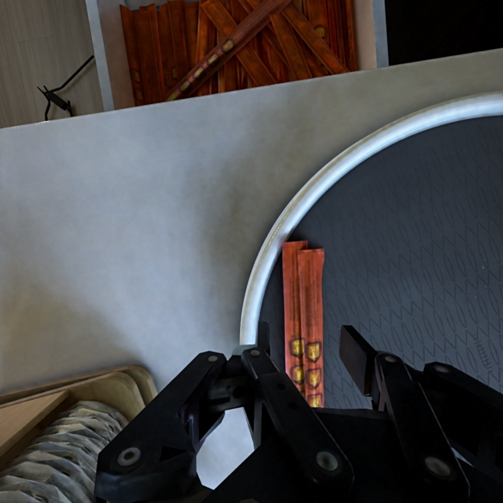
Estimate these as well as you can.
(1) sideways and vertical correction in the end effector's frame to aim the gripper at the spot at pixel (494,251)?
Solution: Right 7.2 inches, then up 1.9 inches.
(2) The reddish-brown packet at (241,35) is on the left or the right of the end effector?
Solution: Left.
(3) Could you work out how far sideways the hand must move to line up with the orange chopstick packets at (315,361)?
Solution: Right 1.0 inches.
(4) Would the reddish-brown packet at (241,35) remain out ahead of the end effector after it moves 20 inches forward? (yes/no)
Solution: No.
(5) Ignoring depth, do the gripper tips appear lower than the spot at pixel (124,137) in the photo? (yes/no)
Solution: Yes.
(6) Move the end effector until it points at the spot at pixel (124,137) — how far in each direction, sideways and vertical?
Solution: Left 6.4 inches, then up 6.2 inches.
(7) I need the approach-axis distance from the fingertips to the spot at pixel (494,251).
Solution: Approx. 2.8 inches.
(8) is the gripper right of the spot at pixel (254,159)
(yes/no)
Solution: Yes.
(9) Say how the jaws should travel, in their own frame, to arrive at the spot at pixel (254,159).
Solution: Left 1.3 inches, then up 5.3 inches, then forward 4.0 inches.
